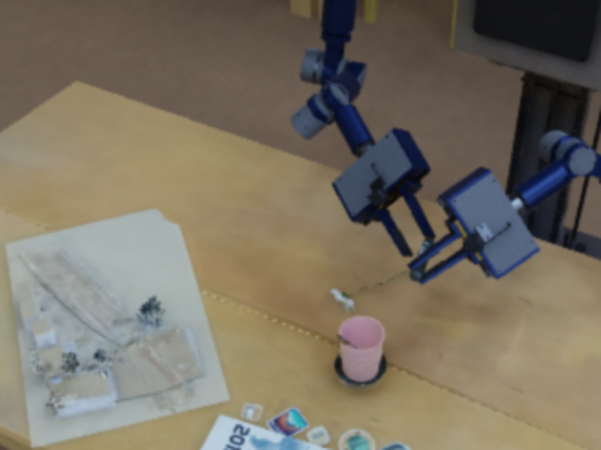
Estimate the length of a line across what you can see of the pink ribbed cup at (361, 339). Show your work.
True span ≈ 11.6 cm
Endpoints: (361, 315), (361, 381)
Apparent span = 381 − 315 = 66 px
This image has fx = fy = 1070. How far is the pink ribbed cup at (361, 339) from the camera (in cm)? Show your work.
Distance from the camera = focal length × true span ÷ apparent span = 1070 × 11.6 ÷ 66 = 188.1 cm
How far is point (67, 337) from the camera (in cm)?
201.6
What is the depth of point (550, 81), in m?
2.266
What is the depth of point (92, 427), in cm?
187.8
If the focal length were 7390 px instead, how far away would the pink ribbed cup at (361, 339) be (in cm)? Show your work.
Distance from the camera = focal length × true span ÷ apparent span = 7390 × 11.6 ÷ 66 = 1298.8 cm
